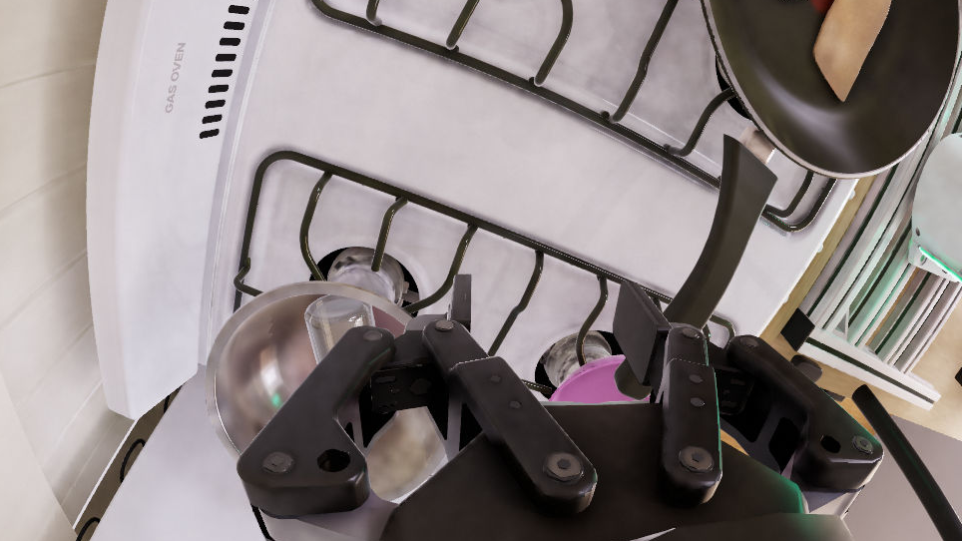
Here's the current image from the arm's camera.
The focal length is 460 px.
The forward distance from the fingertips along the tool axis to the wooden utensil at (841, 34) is thirteen centimetres.
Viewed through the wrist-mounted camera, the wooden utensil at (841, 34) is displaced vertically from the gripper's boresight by fifteen centimetres up.
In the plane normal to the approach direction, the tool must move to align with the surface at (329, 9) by twelve centimetres to the left and thirteen centimetres up.
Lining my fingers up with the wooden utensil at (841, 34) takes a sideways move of twenty-four centimetres to the right.
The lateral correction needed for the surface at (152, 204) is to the left.
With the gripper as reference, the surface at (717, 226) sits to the right.
